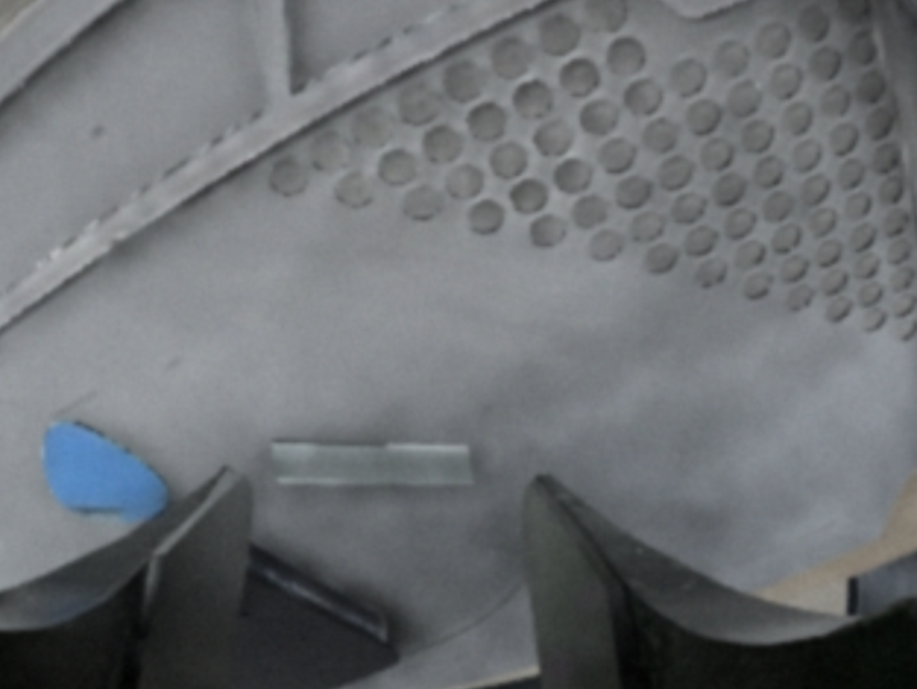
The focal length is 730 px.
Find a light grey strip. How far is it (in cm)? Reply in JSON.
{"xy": [288, 467], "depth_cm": 15.2}
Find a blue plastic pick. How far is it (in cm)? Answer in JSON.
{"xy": [74, 458], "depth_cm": 15.3}
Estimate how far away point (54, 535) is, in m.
0.176
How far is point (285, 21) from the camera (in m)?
0.095
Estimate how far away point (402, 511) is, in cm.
16.7
